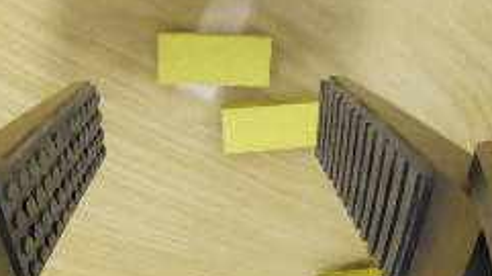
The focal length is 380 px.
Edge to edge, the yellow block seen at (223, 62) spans 2.0cm.
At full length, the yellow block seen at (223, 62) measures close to 4.5cm.
